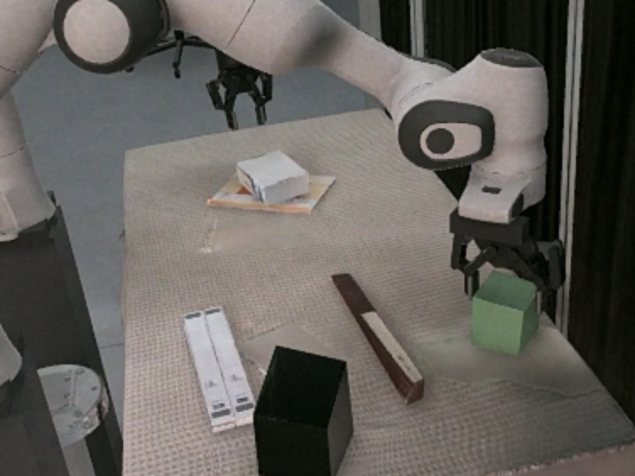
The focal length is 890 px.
1. Along the viewing direction, how far away is the white box located at (271, 184)? [m]
Approximately 1.60 meters.
2. From the camera, how far is the green block located at (492, 308)? [m]
Approximately 1.16 meters.
3. Camera distance of the dark red folding fan located at (355, 299)? [m]
Approximately 1.30 meters.
